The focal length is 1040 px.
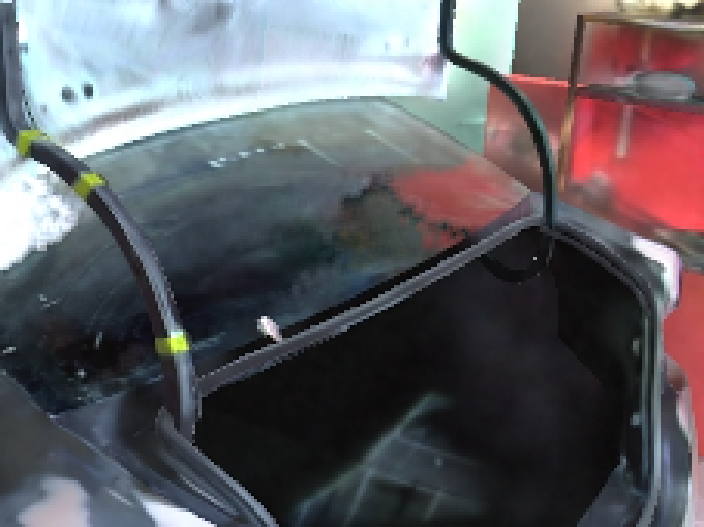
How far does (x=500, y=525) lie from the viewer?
206.4 cm

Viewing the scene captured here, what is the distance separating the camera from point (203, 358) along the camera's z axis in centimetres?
115.1

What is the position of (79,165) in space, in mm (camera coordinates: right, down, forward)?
(-276, -98, 1058)

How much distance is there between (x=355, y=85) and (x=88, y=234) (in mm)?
661

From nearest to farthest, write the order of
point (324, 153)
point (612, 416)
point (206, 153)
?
point (206, 153) < point (324, 153) < point (612, 416)

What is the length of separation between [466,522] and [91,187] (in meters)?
1.287

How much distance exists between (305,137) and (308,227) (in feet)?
0.963

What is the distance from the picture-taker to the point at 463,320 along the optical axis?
2.060 metres

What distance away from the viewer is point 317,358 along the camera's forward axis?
7.362ft

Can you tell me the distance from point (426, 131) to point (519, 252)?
0.976 feet

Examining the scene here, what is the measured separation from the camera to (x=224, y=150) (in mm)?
1557

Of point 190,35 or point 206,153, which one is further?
point 206,153

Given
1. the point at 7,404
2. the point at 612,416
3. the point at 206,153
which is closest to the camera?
the point at 7,404

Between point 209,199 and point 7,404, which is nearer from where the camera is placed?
point 7,404

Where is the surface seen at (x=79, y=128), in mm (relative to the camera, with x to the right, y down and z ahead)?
(-321, -158, 1233)

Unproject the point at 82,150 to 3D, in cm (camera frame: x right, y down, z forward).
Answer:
(-32.7, -13.6, 126.8)

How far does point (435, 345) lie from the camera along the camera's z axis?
82.17 inches

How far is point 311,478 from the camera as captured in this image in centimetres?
220.1

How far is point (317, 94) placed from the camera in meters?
1.710

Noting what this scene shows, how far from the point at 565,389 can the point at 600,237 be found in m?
0.326

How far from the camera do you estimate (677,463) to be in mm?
1859

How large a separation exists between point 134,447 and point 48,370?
0.399ft

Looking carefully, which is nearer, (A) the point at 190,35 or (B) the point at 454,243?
(A) the point at 190,35
